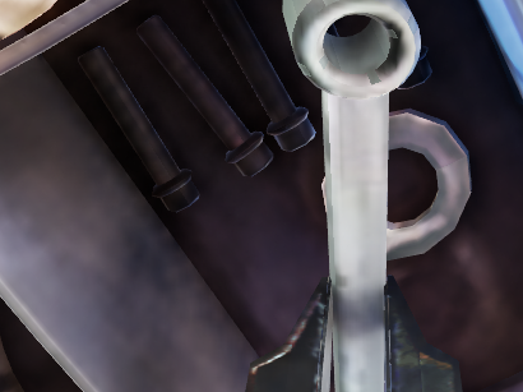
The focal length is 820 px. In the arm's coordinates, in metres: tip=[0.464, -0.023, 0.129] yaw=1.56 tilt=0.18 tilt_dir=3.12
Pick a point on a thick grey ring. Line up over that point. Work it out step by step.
Thick grey ring: pixel (424, 141)
Where the gripper would land: (360, 191)
Error right in the image ≈ 0.016 m
Error up in the image ≈ 0.016 m
Image right, in the arm's axes = (cos(yaw), sin(yaw)) = (cos(1.56), sin(1.56)) = (0.011, 1.000)
Image up, in the arm's axes = (-sin(yaw), cos(yaw)) = (-1.000, 0.011)
Move = error right × image right + error up × image up = 0.016 × (0.011, 1.000) + 0.016 × (-1.000, 0.011) = (-0.016, 0.016) m
Goal = tip + move = (0.464, -0.023) + (-0.016, 0.016) = (0.448, -0.007) m
Length of the move = √((-0.016)² + 0.016²) = 0.023 m
Already lined up (within 0.02 m)? 0.023 ≥ 0.02, so no
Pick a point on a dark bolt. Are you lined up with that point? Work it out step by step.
Dark bolt: pixel (161, 170)
Where the gripper would land: (360, 191)
Error right in the image ≈ -0.050 m
Error up in the image ≈ 0.008 m
Image right, in the arm's axes = (cos(yaw), sin(yaw)) = (cos(1.56), sin(1.56)) = (0.011, 1.000)
Image up, in the arm's axes = (-sin(yaw), cos(yaw)) = (-1.000, 0.011)
Move = error right × image right + error up × image up = -0.050 × (0.011, 1.000) + 0.008 × (-1.000, 0.011) = (-0.009, -0.050) m
Goal = tip + move = (0.464, -0.023) + (-0.009, -0.050) = (0.455, -0.073) m
Length of the move = √((-0.009)² + (-0.050)²) = 0.051 m
Lined up (within 0.02 m)? 0.051 ≥ 0.02, so no
